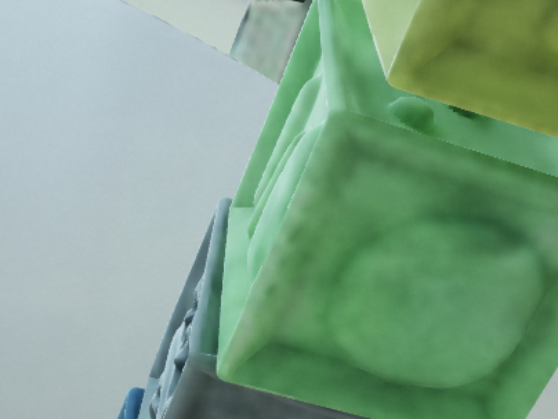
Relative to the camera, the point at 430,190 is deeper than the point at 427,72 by 3.8 cm.
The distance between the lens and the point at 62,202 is 50.2 cm.
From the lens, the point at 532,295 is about 17.7 cm away.
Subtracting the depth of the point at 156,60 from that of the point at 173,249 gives -15.6 cm.
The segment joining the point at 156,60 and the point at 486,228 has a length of 50.7 cm.
